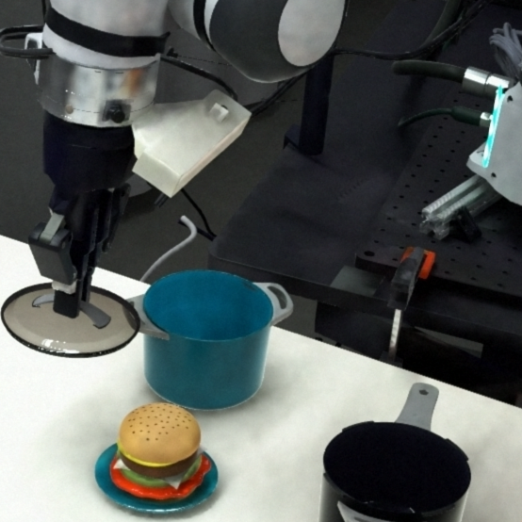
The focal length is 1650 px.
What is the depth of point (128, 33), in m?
1.173
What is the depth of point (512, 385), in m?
1.487
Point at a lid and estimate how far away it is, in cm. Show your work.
Location: (29, 311)
Edge pixels: (0, 314), (140, 327)
Size in the image = sqrt((140 - 0)^2 + (327 - 314)^2) = 141 px
Real size: about 11.3 cm
Distance = focal length * real size / size in the image = 1650 * 11.3 / 141 = 132.2 cm
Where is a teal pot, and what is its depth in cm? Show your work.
Location: (192, 335)
Edge pixels: (143, 354), (280, 321)
Size in the image = sqrt((280 - 143)^2 + (354 - 321)^2) = 141 px
Real size: about 12.3 cm
Distance = focal length * real size / size in the image = 1650 * 12.3 / 141 = 143.9 cm
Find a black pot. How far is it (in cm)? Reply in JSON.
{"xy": [391, 520], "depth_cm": 121.6}
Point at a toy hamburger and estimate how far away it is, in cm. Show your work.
Location: (166, 457)
Edge pixels: (151, 502), (175, 405)
Size in the image = sqrt((175 - 151)^2 + (502 - 405)^2) = 100 px
Real size: about 7.9 cm
Distance = focal length * real size / size in the image = 1650 * 7.9 / 100 = 130.3 cm
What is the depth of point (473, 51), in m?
2.046
